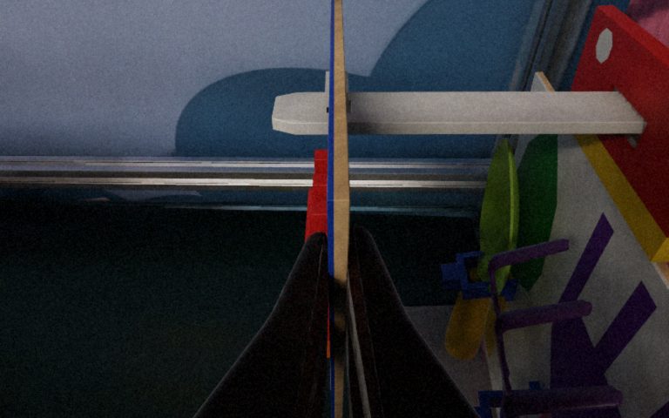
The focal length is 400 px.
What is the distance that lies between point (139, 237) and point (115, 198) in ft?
0.390

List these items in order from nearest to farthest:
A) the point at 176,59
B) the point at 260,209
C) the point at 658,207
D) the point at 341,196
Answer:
the point at 341,196, the point at 658,207, the point at 176,59, the point at 260,209

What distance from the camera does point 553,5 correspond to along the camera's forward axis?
1.174 feet

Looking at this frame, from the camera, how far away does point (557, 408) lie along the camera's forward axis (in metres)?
0.119

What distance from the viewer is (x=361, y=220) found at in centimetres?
52.9

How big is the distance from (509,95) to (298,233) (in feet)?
1.319

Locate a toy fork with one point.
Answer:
(554, 401)

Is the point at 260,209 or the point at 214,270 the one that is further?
the point at 260,209

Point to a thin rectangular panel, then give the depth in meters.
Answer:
[336,205], 0.068 meters

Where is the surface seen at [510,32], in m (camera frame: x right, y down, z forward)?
(0.175, -0.176, 0.399)

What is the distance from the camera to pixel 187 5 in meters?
0.401

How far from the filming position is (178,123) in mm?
491

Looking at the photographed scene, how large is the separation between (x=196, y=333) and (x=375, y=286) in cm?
39.2

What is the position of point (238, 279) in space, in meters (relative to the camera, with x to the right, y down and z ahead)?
(-0.112, 0.082, 0.466)

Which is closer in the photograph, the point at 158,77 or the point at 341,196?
the point at 341,196

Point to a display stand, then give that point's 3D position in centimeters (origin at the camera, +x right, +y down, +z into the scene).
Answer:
(509, 115), at (5.4, -2.9, 12.4)

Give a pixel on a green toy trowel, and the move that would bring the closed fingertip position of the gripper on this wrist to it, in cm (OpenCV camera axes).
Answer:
(500, 215), offset (10.4, -0.7, 15.0)

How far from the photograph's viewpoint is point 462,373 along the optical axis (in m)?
0.364

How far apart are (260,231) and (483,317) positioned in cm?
31.3

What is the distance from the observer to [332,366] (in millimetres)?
111

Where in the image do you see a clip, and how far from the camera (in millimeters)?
[469,291], 261 millimeters

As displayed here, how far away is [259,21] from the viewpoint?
40.9 cm
